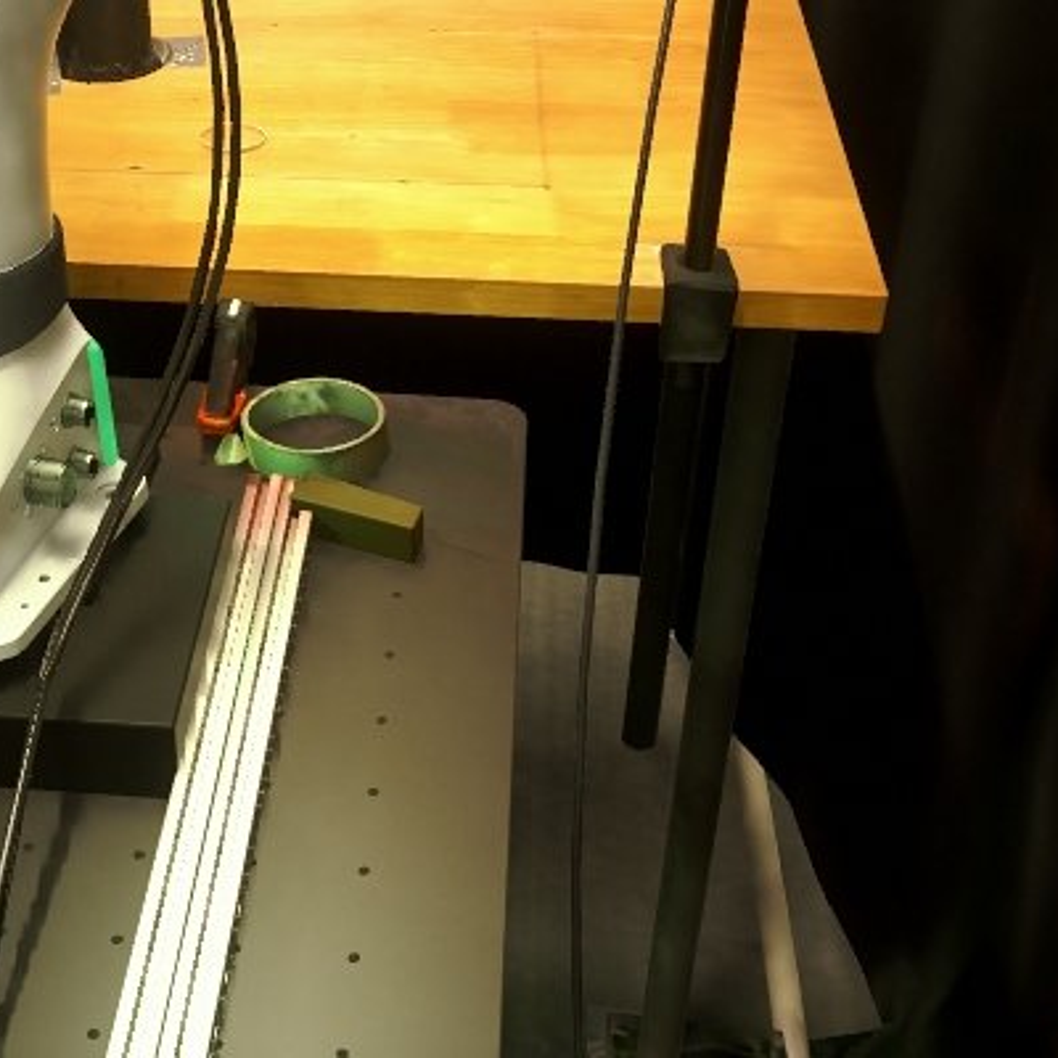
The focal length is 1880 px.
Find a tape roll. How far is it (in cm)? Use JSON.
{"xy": [350, 464], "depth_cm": 106.3}
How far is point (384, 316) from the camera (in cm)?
223.1
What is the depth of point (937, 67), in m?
1.48
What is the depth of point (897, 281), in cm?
158.8
